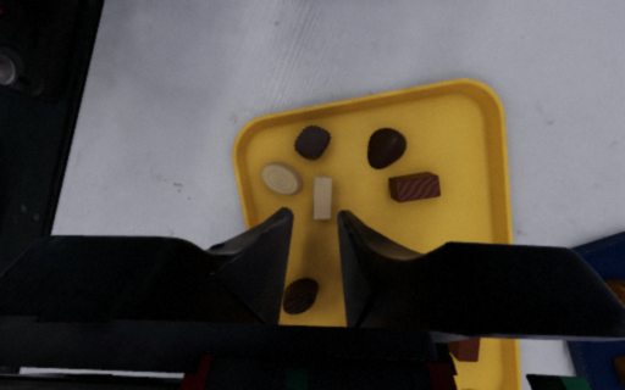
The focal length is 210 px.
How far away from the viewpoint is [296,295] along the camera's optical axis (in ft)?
0.60

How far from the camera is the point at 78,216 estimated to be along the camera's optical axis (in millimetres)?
207

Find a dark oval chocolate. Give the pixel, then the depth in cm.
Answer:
(297, 299), 18.3 cm

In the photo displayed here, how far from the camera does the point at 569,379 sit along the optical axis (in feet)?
0.08

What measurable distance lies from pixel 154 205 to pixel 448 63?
29.3cm

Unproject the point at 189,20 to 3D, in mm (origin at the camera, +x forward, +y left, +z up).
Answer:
(180, 106, 151)

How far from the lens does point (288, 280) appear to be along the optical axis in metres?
0.20

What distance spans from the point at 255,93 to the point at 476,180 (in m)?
0.21

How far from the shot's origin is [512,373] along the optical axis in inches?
7.57

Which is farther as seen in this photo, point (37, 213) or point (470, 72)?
point (37, 213)

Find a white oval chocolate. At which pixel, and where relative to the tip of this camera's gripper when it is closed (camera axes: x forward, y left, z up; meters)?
(292, 184), offset (0.034, 0.019, 0.017)

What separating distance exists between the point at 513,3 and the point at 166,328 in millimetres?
284

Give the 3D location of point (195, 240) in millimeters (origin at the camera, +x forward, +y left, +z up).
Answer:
(204, 114, -45)

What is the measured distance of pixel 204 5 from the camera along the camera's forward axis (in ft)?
0.58

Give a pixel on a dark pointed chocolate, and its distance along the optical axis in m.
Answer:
(382, 156), 0.174 m

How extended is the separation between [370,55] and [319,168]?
0.10 meters

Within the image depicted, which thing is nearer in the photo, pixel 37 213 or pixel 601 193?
pixel 601 193

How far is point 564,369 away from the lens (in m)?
0.20

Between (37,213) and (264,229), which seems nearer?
(264,229)

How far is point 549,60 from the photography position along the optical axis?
0.17 metres
